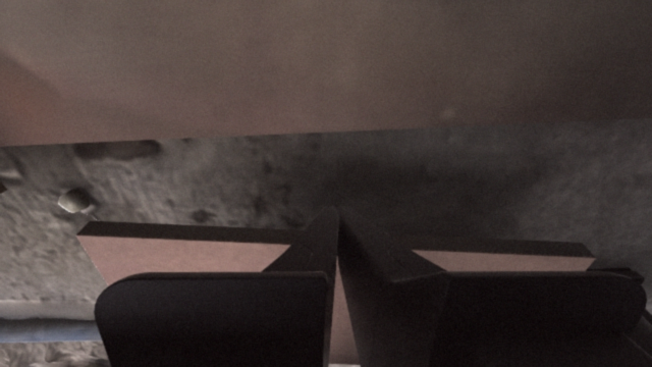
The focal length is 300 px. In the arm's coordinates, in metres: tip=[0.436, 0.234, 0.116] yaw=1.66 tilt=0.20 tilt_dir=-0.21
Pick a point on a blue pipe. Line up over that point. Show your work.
Blue pipe: at (14, 331)
Where the gripper would land: (334, 159)
Gap right in the picture ≈ -0.236 m
Gap up in the picture ≈ -0.156 m
Picture right, in the arm's axes = (cos(yaw), sin(yaw)) = (cos(1.66), sin(1.66)) = (-0.089, 0.996)
Picture up, in the arm's axes = (-sin(yaw), cos(yaw)) = (-0.996, -0.089)
Move = gap right × picture right + gap up × picture up = -0.236 × (-0.089, 0.996) + (-0.156) × (-0.996, -0.089) = (0.176, -0.221) m
Goal = tip + move = (0.436, 0.234) + (0.176, -0.221) = (0.612, 0.013) m
Distance to move = √(0.176² + (-0.221)²) = 0.283 m
Lined up already (within 0.02 m)? 0.283 ≥ 0.02, so no
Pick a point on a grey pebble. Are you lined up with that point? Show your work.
Grey pebble: at (69, 200)
Where the gripper would land: (334, 159)
Gap right in the picture ≈ -0.140 m
Gap up in the picture ≈ -0.027 m
Picture right, in the arm's axes = (cos(yaw), sin(yaw)) = (cos(1.66), sin(1.66)) = (-0.089, 0.996)
Picture up, in the arm's axes = (-sin(yaw), cos(yaw)) = (-0.996, -0.089)
Move = gap right × picture right + gap up × picture up = -0.140 × (-0.089, 0.996) + (-0.027) × (-0.996, -0.089) = (0.039, -0.137) m
Goal = tip + move = (0.436, 0.234) + (0.039, -0.137) = (0.475, 0.097) m
Distance to move = √(0.039² + (-0.137)²) = 0.142 m
Lined up (within 0.02 m)? 0.142 ≥ 0.02, so no
